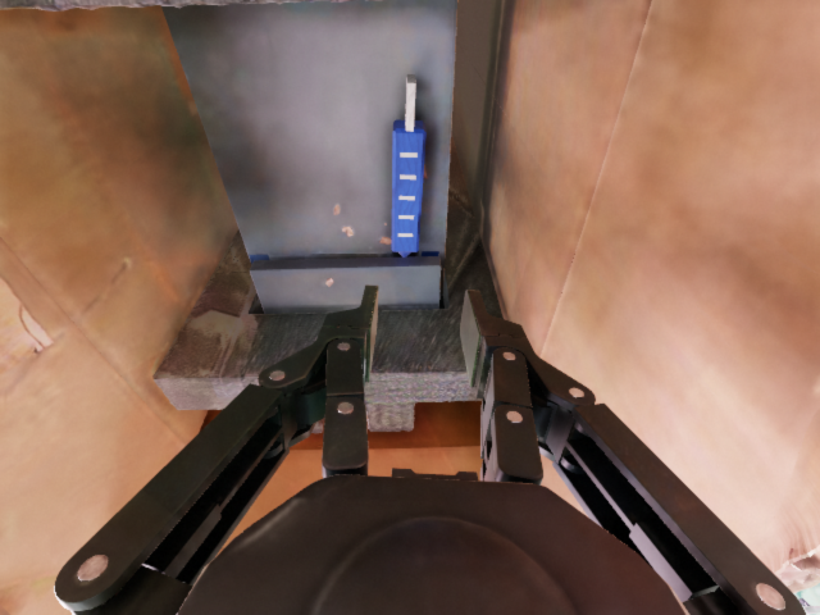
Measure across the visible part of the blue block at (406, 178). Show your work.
Actual size ≈ 12.3 cm
Edges: (402, 257), (413, 74)
Apparent size = √((413 - 402)² + (257 - 74)²) = 183 px
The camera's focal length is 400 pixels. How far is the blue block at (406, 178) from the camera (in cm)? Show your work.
Distance from the camera = focal length × actual size / apparent size = 400 × 12.3 / 183 = 26.9 cm
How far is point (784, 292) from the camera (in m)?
0.09
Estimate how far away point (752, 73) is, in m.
0.10
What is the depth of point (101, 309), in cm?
25.2
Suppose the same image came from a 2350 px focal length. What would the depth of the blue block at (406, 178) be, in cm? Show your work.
Distance from the camera = focal length × actual size / apparent size = 2350 × 12.3 / 183 = 158.0 cm
